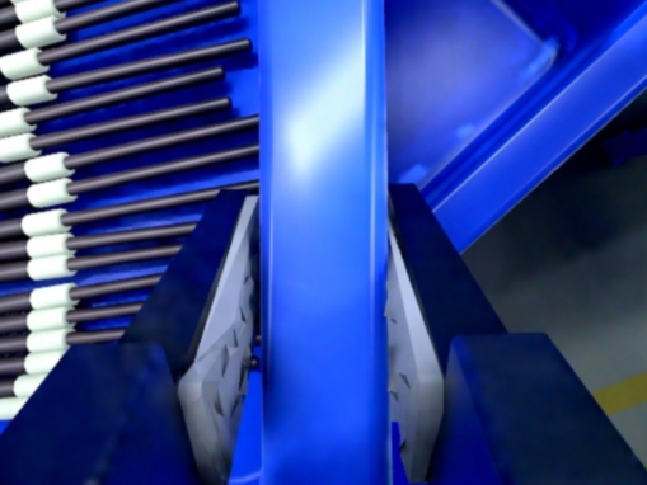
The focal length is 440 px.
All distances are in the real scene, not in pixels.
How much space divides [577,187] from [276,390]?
38.95 inches

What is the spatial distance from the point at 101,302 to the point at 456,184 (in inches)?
3.46

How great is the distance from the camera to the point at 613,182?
0.874m

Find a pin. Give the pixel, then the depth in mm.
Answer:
(12,230), 99 mm

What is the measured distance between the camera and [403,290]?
4.7 centimetres

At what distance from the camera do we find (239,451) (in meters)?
0.093

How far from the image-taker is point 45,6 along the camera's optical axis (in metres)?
0.097

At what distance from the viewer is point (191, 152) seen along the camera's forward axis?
0.320 feet

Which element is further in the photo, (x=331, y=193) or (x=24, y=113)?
(x=24, y=113)

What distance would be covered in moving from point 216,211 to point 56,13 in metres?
0.073

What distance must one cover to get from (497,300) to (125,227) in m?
0.920

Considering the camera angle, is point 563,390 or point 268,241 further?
point 268,241

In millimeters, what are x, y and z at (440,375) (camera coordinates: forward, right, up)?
(37, 10, -11)

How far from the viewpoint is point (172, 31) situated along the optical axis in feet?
0.307

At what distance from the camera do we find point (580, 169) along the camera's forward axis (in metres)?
0.885

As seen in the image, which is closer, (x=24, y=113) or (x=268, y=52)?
(x=268, y=52)

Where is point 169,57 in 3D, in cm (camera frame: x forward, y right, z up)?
(9.2, -3.2, 3.9)

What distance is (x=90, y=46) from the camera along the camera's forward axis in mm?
96
